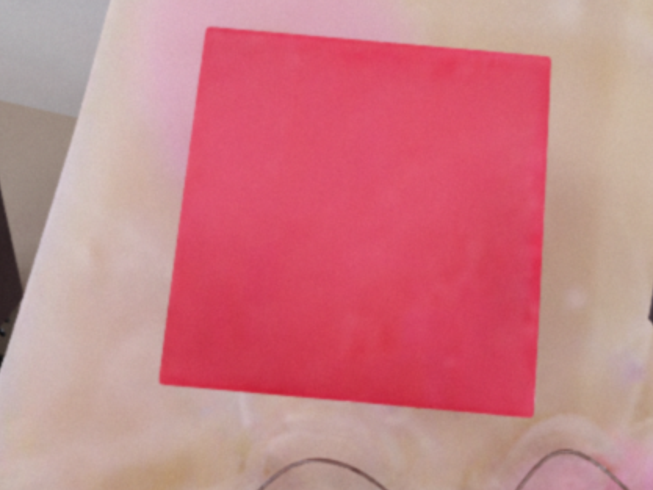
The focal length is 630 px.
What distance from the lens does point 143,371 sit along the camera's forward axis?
0.20m

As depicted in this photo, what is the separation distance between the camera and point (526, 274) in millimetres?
112

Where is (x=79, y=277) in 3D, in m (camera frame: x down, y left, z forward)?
(0.010, 0.079, 0.204)

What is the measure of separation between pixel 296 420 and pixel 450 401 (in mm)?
99

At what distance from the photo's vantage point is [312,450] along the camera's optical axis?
7.92 inches

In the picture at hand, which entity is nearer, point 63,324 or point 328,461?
point 328,461

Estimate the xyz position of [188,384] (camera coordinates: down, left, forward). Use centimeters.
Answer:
(2.4, 2.4, 11.2)

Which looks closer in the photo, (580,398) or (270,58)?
(270,58)

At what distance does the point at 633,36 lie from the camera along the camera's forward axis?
0.682ft

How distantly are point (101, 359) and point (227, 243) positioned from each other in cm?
11.1

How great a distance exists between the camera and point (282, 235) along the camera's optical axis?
113 mm

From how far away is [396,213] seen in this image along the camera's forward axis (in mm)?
113

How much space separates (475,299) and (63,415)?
147mm

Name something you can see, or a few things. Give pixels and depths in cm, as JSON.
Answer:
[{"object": "red box", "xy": [298, 226], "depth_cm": 11.3}]

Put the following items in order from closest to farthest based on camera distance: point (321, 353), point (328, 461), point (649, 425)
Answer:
point (321, 353), point (328, 461), point (649, 425)

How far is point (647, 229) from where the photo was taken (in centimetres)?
20.4

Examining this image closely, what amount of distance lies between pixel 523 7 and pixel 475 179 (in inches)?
4.93

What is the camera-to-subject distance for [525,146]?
113mm
